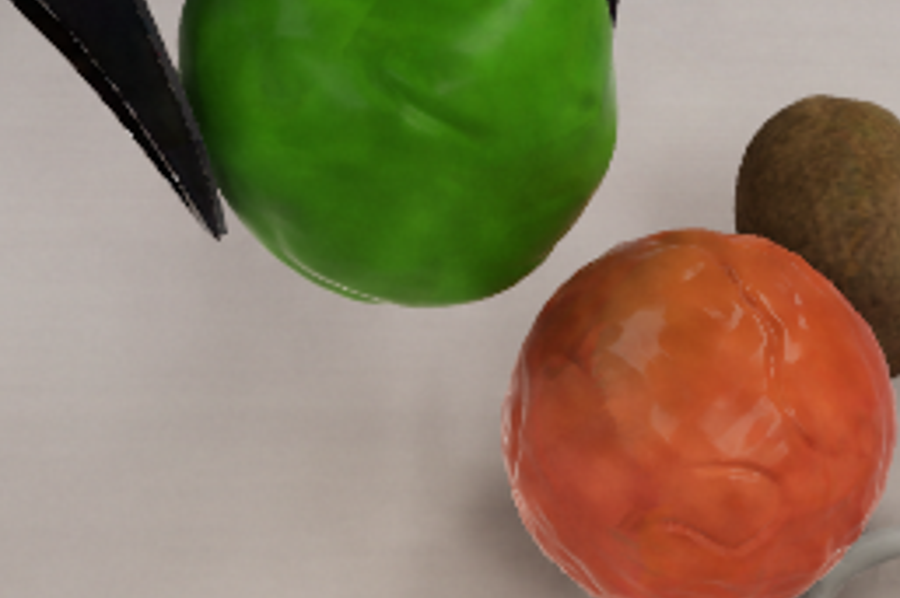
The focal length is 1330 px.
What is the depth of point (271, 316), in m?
0.326
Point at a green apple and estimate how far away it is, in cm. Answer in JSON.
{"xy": [358, 78], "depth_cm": 21.4}
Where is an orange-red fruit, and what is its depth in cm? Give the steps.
Position in the image: (733, 393)
Edge pixels: (557, 287), (836, 566)
Size in the image = sqrt((836 - 557)^2 + (566 - 287)^2) = 395 px
True size ≈ 7.2 cm
Distance = focal length * true size / size in the image = 1330 * 7.2 / 395 = 24.2 cm
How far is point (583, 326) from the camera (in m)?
0.237
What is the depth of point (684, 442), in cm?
22.4
